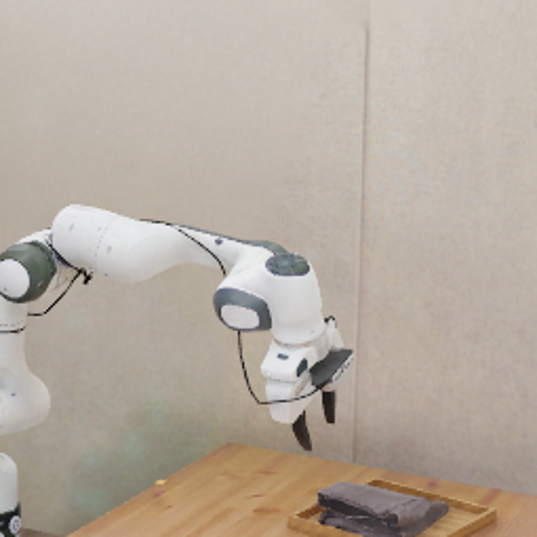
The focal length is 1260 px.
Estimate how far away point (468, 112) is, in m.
2.444
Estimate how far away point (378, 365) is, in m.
2.630
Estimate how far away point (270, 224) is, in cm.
268.1
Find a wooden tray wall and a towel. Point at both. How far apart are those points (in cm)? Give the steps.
Wooden tray wall: pixel (312, 525), depth: about 223.9 cm
Towel: pixel (413, 519), depth: about 221.0 cm
Offset in the image plane: about 17.4 cm
Depth offset = 223.9 - 221.0 = 2.9 cm
Straight-line distance = sqrt(offset in the image plane^2 + depth offset^2) = sqrt(17.4^2 + 2.9^2) = 17.6 cm
